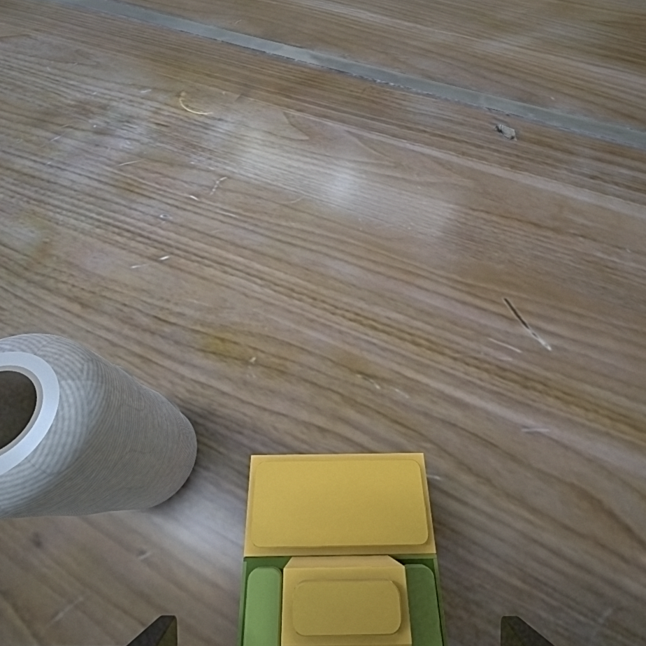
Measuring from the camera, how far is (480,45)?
35.0cm

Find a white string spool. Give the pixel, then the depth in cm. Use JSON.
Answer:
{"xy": [113, 433], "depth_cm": 10.7}

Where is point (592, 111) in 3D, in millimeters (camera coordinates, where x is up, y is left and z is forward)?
(176, -224, 305)

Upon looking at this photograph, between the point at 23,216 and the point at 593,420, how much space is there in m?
0.371

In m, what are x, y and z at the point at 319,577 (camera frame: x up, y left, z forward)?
(-0.066, 0.001, 0.097)

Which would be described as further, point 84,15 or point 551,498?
point 84,15

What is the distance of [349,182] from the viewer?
269mm

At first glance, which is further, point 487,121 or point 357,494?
point 487,121

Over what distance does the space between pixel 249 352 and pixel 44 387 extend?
0.116 m

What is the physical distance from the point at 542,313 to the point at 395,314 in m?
0.087

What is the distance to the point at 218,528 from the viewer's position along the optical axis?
0.170 metres

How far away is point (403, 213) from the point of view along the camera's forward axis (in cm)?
25.6

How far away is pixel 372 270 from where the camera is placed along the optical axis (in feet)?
0.769

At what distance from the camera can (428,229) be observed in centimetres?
24.9

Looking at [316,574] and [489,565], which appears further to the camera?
[489,565]

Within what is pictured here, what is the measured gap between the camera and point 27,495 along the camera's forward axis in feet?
0.296

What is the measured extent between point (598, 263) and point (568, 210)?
46 millimetres

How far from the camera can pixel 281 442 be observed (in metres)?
0.187
